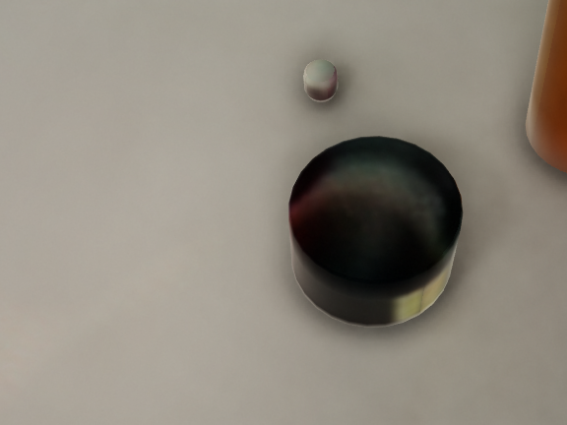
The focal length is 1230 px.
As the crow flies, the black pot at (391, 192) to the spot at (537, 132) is 6.2 cm.
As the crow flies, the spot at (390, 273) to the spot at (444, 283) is 3.3 cm.
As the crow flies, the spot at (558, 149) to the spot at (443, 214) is 5.6 cm.
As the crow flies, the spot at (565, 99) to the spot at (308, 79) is 8.8 cm.
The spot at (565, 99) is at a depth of 36.6 cm.
